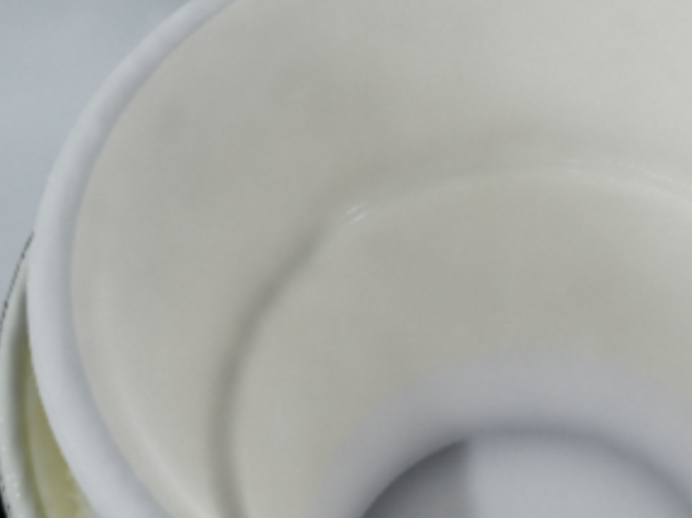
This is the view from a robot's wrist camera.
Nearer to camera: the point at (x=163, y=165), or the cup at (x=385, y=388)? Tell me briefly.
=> The closer one is the point at (x=163, y=165).
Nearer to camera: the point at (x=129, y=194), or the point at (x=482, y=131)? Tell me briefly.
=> The closer one is the point at (x=129, y=194).
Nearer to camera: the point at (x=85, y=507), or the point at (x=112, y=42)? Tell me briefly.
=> The closer one is the point at (x=85, y=507).
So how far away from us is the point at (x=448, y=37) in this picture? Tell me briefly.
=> Close to 11.0 centimetres.
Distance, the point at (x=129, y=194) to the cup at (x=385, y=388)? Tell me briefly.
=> About 5.5 centimetres apart.
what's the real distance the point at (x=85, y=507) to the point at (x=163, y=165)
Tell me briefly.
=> Somewhere around 3.2 centimetres.
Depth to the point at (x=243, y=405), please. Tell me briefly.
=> It's about 10.8 centimetres away.
